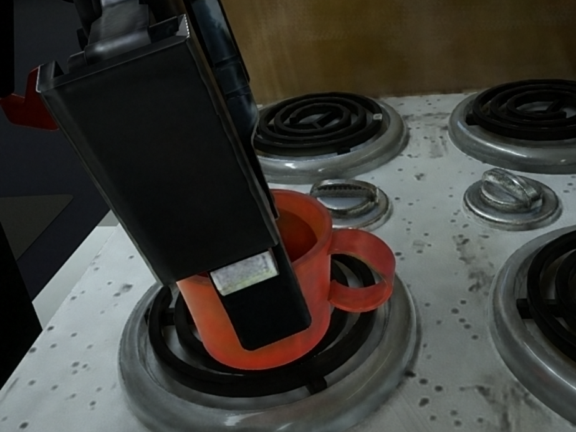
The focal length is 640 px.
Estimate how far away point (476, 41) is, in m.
0.509
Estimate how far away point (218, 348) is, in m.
0.210
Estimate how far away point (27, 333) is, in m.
0.550
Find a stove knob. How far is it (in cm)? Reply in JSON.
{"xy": [502, 197], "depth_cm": 35.4}
